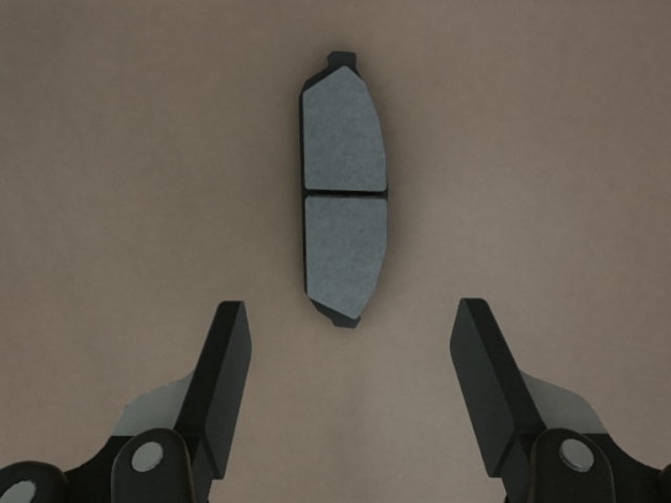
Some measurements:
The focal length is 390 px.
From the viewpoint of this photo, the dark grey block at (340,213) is 157 mm away.
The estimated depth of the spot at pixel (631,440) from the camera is 195 mm.
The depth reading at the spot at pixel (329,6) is 156 mm.
